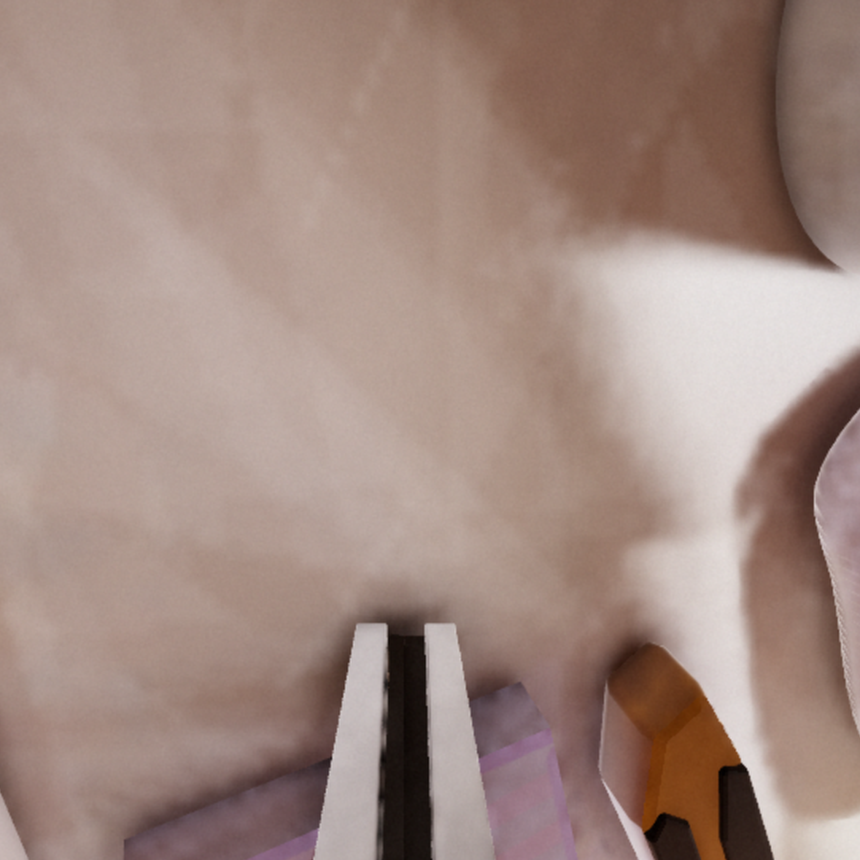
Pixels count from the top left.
Q1. the spot at pixel (x=843, y=30) or the spot at pixel (x=695, y=722) closer to fingers
A1. Closest is the spot at pixel (x=695, y=722).

Q2. Is the gripper's aim off the orange utility knife by no more than 2.3 cm?
A2. No

Q3. Depth to the orange utility knife, please. A rough figure will do.
A3. Close to 10 cm.

